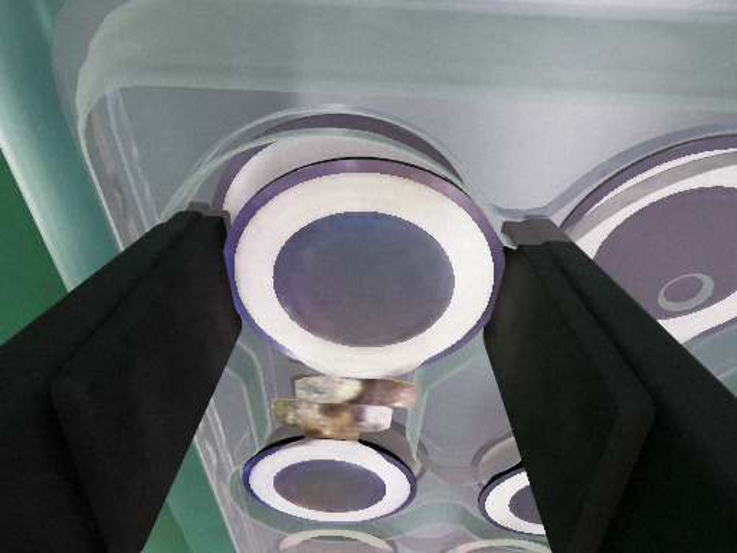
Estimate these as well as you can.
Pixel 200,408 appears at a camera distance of 6.4 cm.
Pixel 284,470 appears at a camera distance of 11.4 cm.
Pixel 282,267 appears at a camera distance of 7.2 cm.
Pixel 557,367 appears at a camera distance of 5.0 cm.
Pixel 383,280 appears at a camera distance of 7.3 cm.
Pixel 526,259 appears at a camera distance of 6.1 cm.
